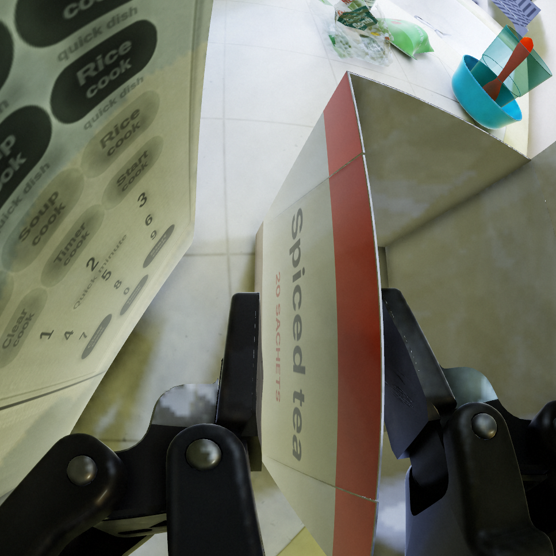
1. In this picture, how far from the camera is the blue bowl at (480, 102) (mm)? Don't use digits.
Two hundred seventy-one millimetres
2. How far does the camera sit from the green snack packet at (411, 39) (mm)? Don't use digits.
Two hundred ninety-three millimetres
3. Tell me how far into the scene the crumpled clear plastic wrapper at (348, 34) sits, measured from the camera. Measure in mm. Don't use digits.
Two hundred fifty-six millimetres
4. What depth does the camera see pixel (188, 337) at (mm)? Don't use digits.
One hundred sixty-five millimetres
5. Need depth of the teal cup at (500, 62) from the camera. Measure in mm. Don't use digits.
Two hundred thirty millimetres
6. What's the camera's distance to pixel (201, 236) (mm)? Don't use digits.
One hundred eighty millimetres
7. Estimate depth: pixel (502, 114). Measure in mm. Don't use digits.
Two hundred sixty-five millimetres
